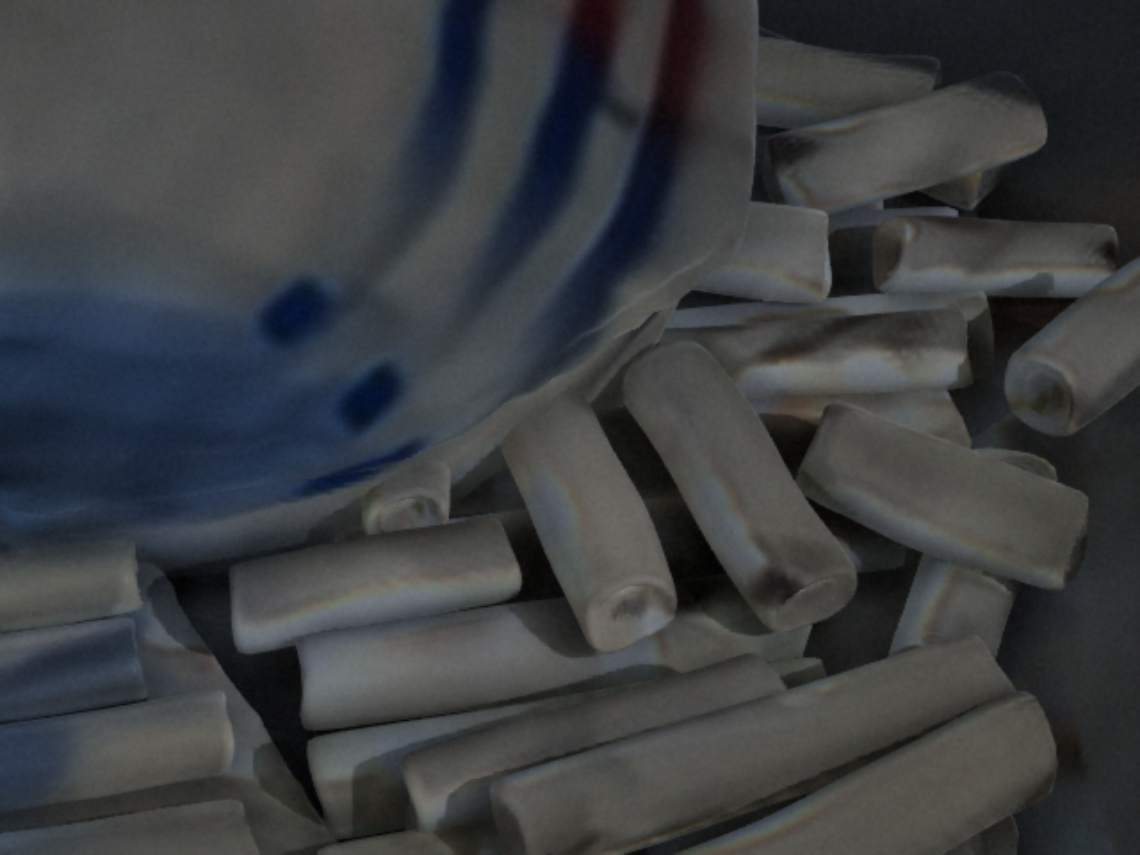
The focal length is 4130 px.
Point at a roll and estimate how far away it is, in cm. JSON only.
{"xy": [437, 556], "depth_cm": 75.4}
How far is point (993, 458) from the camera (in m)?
0.762
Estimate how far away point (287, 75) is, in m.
0.769
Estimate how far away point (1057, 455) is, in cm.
80.4
